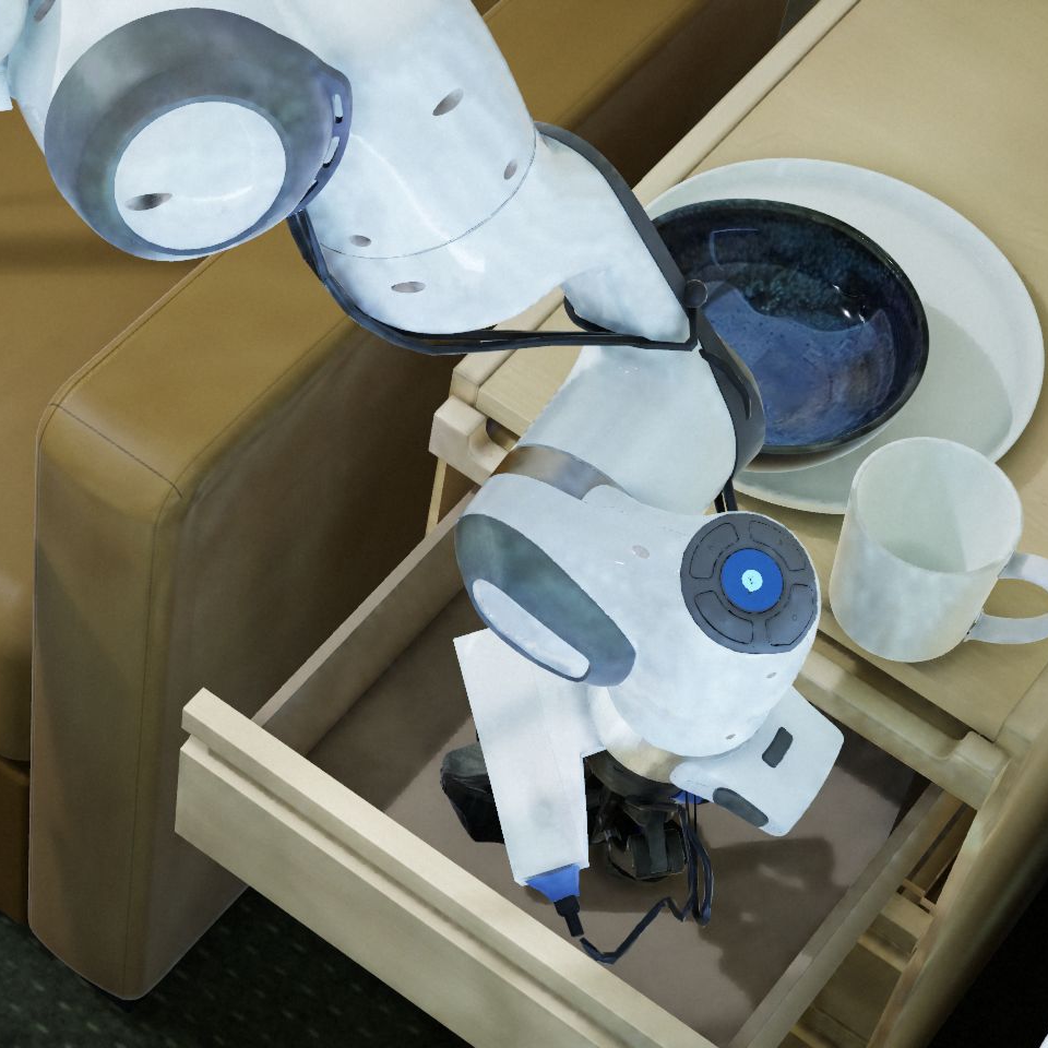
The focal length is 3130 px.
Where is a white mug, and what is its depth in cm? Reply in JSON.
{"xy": [954, 516], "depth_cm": 172.3}
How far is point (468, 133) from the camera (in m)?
1.291
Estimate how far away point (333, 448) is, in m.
1.965
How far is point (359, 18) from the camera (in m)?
1.259
